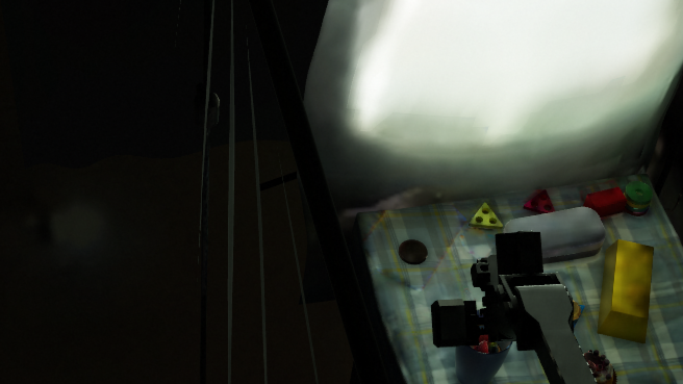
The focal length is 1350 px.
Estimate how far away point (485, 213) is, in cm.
212.8
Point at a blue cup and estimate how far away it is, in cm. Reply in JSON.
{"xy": [474, 372], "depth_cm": 188.2}
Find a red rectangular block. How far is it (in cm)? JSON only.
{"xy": [606, 201], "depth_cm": 213.6}
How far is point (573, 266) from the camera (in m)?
2.09
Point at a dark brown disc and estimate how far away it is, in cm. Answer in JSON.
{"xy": [415, 252], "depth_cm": 205.8}
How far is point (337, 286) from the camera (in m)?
0.78
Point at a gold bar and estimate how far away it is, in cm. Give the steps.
Location: (615, 311)
Edges: (601, 288), (650, 293)
Apparent size = sqrt((650 - 601)**2 + (293 - 288)**2) = 49 px
Physical size ~ 7.7 cm
Distance from the camera = focal length * physical size / apparent size = 1350 * 7.7 / 49 = 212.1 cm
